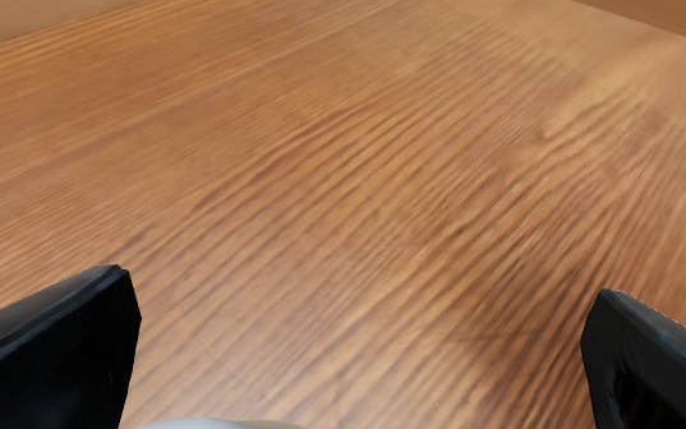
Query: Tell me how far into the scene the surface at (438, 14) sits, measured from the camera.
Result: I'd estimate 52.2 centimeters.
